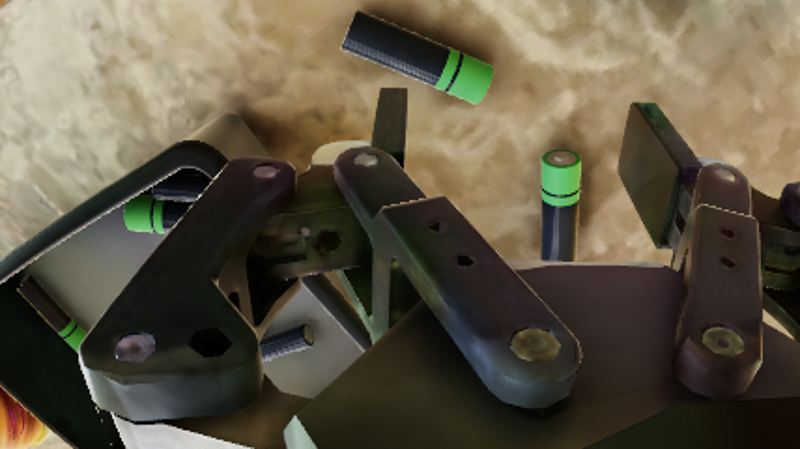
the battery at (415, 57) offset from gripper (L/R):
left 3 centimetres
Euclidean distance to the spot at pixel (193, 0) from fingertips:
12 centimetres
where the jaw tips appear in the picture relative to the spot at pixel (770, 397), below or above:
above
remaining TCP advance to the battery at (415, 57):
4 centimetres
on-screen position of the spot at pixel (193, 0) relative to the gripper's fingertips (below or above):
above
